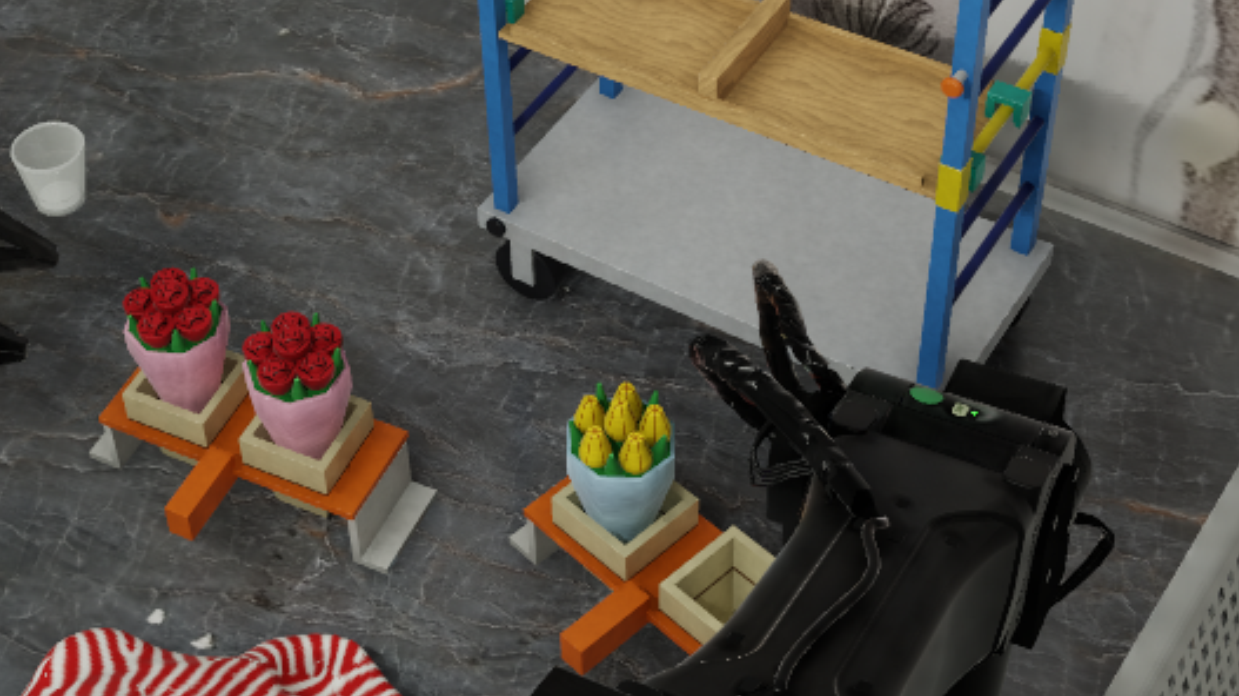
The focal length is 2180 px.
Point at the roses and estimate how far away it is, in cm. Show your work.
Position in the image: (186, 339)
Edge pixels: (126, 340), (228, 340)
Apparent size = 228 - 126 = 102 px
Physical size ≈ 5.1 cm
Depth = focal length * physical size / apparent size = 2180 * 5.1 / 102 = 109.0 cm
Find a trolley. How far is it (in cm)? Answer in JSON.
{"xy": [955, 288], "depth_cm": 106.5}
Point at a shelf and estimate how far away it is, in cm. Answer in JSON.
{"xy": [838, 74], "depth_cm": 107.4}
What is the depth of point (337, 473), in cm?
110.2
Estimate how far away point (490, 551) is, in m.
1.116
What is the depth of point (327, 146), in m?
1.361
